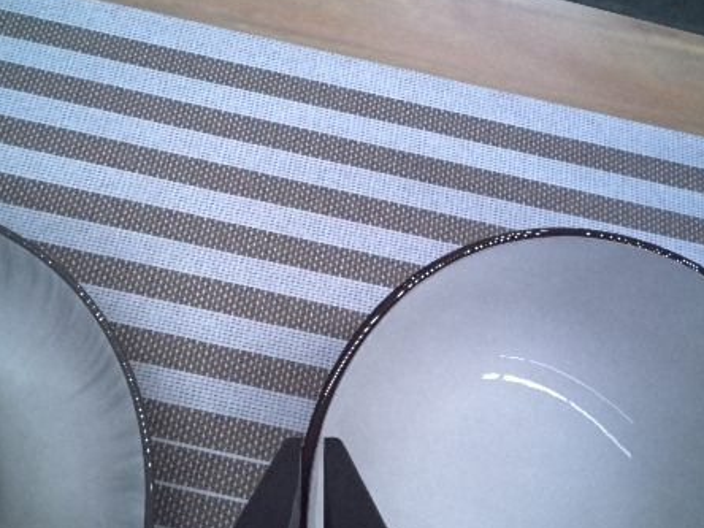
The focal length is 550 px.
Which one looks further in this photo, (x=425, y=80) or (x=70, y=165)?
(x=425, y=80)

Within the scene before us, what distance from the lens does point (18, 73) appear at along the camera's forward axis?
203 mm

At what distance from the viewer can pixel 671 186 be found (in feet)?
0.77

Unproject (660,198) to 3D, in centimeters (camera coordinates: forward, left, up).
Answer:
(23.2, -12.3, 2.6)

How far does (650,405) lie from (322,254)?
0.362 feet

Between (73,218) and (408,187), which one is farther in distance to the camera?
(408,187)

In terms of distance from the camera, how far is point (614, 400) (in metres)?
0.16

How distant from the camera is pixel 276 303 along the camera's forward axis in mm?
194

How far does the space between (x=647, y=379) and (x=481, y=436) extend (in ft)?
0.15

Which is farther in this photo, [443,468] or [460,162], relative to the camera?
[460,162]

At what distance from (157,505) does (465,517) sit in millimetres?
95

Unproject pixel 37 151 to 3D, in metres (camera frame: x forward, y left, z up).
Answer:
(0.196, 0.118, 0.042)

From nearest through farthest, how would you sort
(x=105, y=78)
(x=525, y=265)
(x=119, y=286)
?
(x=525, y=265)
(x=119, y=286)
(x=105, y=78)

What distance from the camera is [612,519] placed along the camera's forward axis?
15.3 centimetres

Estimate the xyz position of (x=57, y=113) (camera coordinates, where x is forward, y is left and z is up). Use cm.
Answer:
(20.1, 11.3, 5.8)

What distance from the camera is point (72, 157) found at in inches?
7.77

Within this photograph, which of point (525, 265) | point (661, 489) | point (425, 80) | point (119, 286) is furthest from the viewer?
point (425, 80)

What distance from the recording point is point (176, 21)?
0.22 m

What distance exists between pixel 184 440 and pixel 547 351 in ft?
0.38

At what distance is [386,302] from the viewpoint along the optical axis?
0.11 m

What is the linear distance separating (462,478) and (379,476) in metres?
0.02

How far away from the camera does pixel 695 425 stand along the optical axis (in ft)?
0.48

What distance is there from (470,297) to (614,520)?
73 mm
